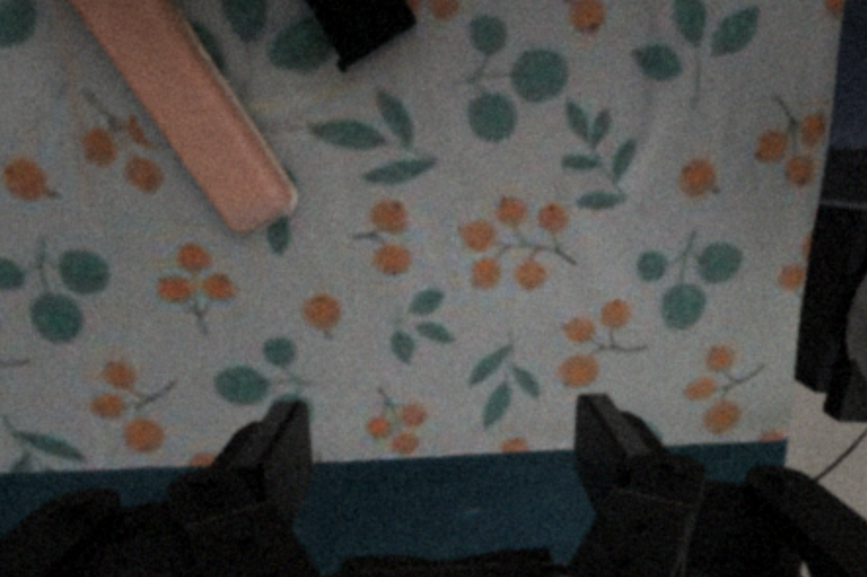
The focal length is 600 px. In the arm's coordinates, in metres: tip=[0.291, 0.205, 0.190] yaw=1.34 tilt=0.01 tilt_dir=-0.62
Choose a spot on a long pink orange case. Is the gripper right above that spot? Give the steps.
Long pink orange case: at (155, 73)
Going straight down, the gripper lands at: (443, 260)
Offset right in the picture ≈ -0.162 m
Offset up in the picture ≈ 0.113 m
Picture right, in the arm's axes = (cos(yaw), sin(yaw)) = (cos(1.34), sin(1.34)) = (0.229, 0.973)
Picture up, in the arm's axes = (-sin(yaw), cos(yaw)) = (-0.973, 0.229)
Move = offset right * picture right + offset up * picture up = -0.162 * (0.229, 0.973) + 0.113 * (-0.973, 0.229) = (-0.147, -0.132) m
New position = tip + move = (0.291, 0.205) + (-0.147, -0.132) = (0.144, 0.073) m
Length of the move = sqrt((-0.147)^2 + (-0.132)^2) = 0.198 m
Lined up (within 0.02 m)? 0.198 >= 0.02, so no
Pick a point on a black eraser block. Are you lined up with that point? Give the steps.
Black eraser block: at (372, 16)
Going straight down, the gripper lands at: (443, 260)
Offset right in the picture ≈ -0.037 m
Offset up in the picture ≈ 0.142 m
Picture right, in the arm's axes = (cos(yaw), sin(yaw)) = (cos(1.34), sin(1.34)) = (0.229, 0.973)
Picture up, in the arm's axes = (-sin(yaw), cos(yaw)) = (-0.973, 0.229)
Move = offset right * picture right + offset up * picture up = -0.037 * (0.229, 0.973) + 0.142 * (-0.973, 0.229) = (-0.147, -0.003) m
New position = tip + move = (0.291, 0.205) + (-0.147, -0.003) = (0.144, 0.202) m
Length of the move = sqrt((-0.147)^2 + (-0.003)^2) = 0.147 m
Lined up (within 0.02 m)? 0.147 >= 0.02, so no
